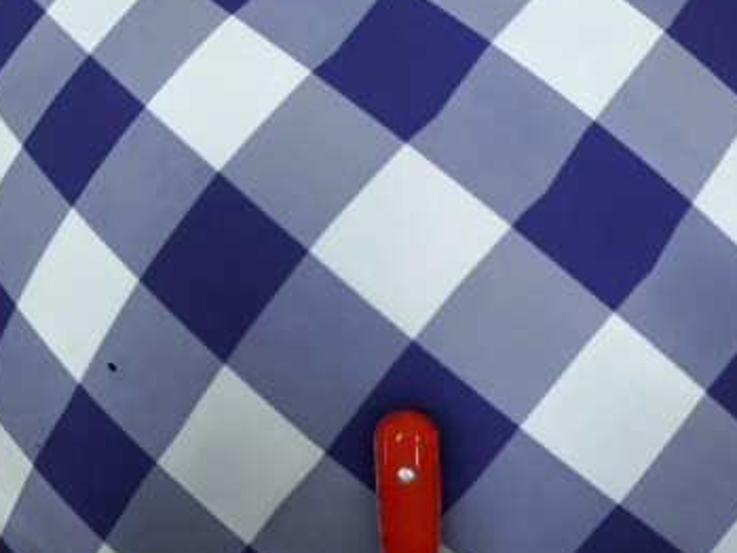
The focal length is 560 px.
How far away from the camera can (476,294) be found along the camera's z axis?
0.154 m

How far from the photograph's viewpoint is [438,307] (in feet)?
0.510

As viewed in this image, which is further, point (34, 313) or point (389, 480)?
point (34, 313)

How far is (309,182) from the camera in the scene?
6.45 inches

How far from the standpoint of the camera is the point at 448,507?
15.1cm

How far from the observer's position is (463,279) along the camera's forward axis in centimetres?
15.5

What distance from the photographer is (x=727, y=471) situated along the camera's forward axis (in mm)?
138

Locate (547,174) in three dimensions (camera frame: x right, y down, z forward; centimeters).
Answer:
(5.2, -3.0, 15.3)

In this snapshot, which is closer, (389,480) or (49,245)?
(389,480)

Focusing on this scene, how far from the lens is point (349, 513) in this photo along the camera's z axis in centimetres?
15.6

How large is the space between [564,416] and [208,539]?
119 millimetres

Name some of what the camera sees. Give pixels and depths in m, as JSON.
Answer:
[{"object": "spoon", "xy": [408, 482], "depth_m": 0.139}]

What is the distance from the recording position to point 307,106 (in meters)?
0.166

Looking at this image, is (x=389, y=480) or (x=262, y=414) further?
(x=262, y=414)

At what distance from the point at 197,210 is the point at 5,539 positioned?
15.8 centimetres

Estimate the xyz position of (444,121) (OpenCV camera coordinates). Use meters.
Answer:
(0.022, -0.046, 0.159)

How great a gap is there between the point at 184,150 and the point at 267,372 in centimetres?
7.5

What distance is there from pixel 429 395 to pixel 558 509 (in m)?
0.052
